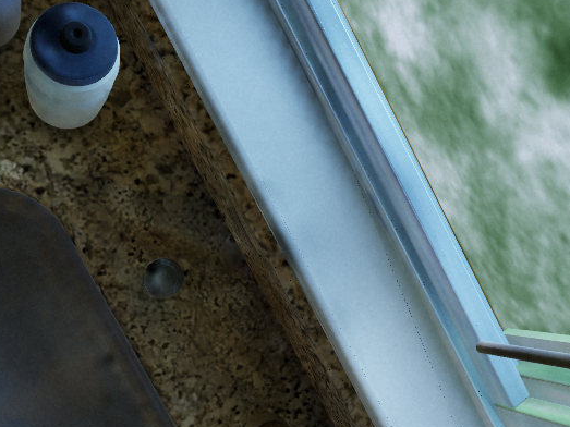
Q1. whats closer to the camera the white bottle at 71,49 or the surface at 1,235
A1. I'd say the white bottle at 71,49.

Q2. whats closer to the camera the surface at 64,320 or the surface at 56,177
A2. I'd say the surface at 56,177.

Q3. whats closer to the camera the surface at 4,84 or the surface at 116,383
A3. I'd say the surface at 4,84.

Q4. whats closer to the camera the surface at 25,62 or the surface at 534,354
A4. I'd say the surface at 534,354.

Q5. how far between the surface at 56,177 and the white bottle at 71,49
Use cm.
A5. Roughly 23.9 cm.

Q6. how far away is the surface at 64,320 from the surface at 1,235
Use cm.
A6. Around 13.3 cm, point to point.

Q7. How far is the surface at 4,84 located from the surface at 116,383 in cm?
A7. My estimate is 43.4 cm.

